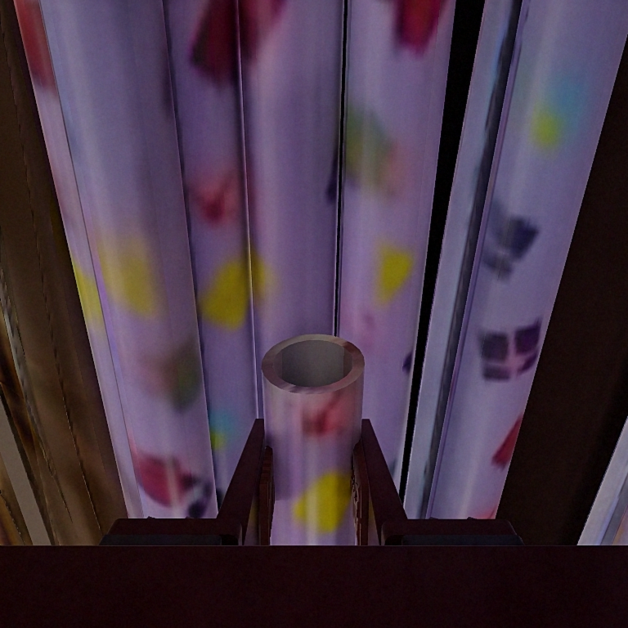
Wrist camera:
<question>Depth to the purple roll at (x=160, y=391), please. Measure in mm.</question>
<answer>201</answer>
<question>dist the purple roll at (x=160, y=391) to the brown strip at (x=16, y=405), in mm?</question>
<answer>92</answer>
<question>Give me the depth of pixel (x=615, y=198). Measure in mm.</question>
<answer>222</answer>
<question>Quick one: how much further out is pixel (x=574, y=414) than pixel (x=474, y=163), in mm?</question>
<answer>71</answer>
